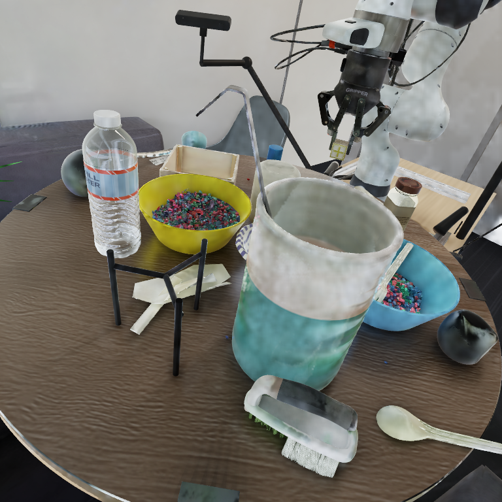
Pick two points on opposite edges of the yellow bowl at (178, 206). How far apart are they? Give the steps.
Actual span: about 15.8 cm
Edges: (142, 214), (250, 214)
Span in pixels = 250 - 142 = 108 px
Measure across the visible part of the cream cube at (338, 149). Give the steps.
Actual span: about 4.0 cm
Edges: (336, 159), (341, 139)
Span in pixels = sqrt((341 - 336)^2 + (159 - 139)^2) = 21 px
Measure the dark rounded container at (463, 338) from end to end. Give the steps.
Actual span: about 6.7 cm
Edges: (446, 355), (483, 318)
Span in pixels = sqrt((483 - 446)^2 + (355 - 318)^2) = 52 px
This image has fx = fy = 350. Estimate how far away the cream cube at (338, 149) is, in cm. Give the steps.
Distance = focal length * actual span / span in pixels = 350 * 4.0 / 21 = 66.7 cm
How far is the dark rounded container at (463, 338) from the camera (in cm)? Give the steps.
Distance = focal length * actual span / span in pixels = 350 * 6.7 / 52 = 45.1 cm
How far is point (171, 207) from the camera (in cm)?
59.4
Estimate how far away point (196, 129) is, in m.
2.18
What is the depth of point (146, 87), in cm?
181.5
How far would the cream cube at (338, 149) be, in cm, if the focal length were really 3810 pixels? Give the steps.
Distance = focal length * actual span / span in pixels = 3810 * 4.0 / 21 = 725.7 cm
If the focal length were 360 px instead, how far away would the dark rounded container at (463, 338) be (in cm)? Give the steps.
Distance = focal length * actual span / span in pixels = 360 * 6.7 / 52 = 46.4 cm
